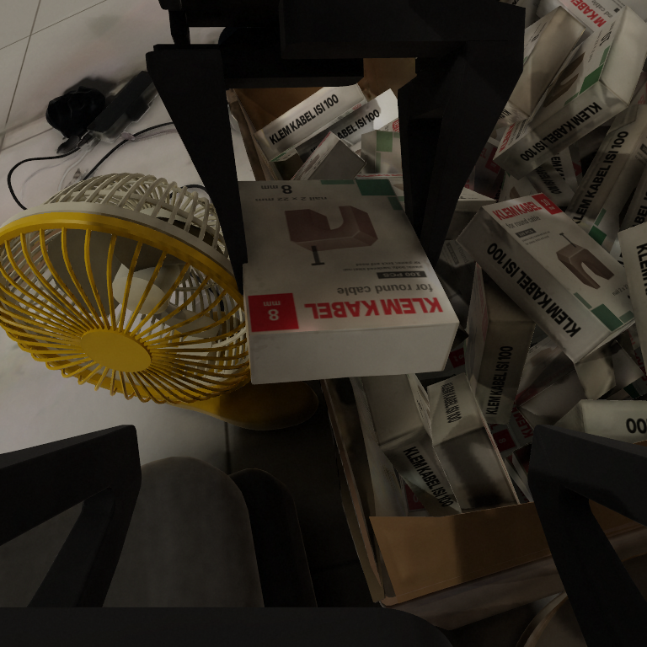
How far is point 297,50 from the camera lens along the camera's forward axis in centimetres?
15.9

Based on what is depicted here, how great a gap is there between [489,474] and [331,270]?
0.125 m

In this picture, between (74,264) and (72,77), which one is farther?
(72,77)

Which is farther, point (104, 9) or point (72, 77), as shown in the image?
point (104, 9)

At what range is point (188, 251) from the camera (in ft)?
1.200

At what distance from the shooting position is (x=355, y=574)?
432mm

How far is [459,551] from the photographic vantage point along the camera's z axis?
22.1 cm

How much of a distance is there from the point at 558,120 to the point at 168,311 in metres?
0.356

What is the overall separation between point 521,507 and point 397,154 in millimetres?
273

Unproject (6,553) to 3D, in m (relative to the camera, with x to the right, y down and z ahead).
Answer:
(-0.180, 0.131, 0.312)

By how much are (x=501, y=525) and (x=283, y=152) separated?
323 mm

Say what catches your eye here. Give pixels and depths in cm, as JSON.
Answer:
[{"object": "small white box", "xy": [335, 305], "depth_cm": 17.1}]

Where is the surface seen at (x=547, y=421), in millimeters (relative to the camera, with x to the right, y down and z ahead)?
(129, 57, 317)

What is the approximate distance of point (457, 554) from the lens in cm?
22.1

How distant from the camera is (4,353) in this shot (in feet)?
2.287

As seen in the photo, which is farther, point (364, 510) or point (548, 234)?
point (548, 234)

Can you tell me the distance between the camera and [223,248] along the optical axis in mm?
509

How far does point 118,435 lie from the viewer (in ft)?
0.343
